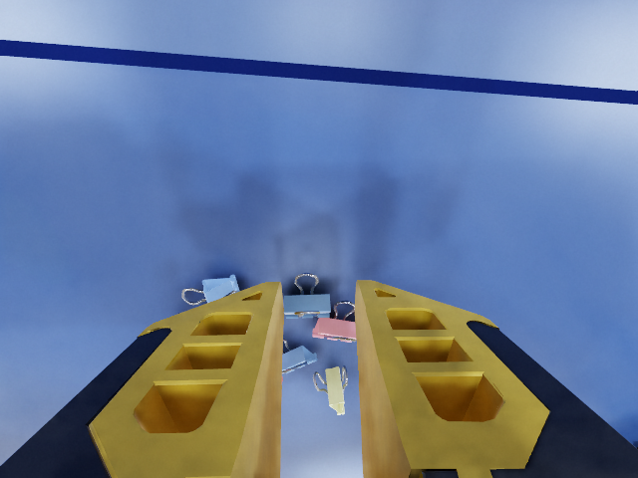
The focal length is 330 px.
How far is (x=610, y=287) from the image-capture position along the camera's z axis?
0.112m

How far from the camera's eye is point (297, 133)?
0.075m

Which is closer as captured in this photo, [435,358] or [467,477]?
[467,477]

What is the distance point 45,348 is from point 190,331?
9.3 cm

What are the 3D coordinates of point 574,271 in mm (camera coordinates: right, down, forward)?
(83, 10, 106)

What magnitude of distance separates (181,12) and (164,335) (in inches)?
2.41

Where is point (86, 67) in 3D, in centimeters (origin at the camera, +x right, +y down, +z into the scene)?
(-4.7, -3.4, 6.5)

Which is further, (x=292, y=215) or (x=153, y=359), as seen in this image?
(x=292, y=215)

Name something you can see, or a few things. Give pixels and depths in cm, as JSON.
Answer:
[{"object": "blue binder clip", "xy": [312, 301], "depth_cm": 10.3}, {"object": "yellow binder clip", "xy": [336, 381], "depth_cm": 12.8}, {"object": "pink binder clip", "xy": [342, 333], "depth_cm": 10.9}]

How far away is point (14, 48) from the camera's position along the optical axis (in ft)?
0.207

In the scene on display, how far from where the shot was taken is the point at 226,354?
0.204 feet

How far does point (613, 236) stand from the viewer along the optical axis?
98 mm

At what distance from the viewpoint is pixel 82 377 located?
0.431 ft

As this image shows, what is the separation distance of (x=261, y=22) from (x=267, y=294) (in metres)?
0.059

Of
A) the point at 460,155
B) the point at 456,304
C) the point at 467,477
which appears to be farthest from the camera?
the point at 456,304

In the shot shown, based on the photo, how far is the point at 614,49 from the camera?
0.067 meters

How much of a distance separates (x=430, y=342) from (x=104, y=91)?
83 millimetres

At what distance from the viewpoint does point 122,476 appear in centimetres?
3.5
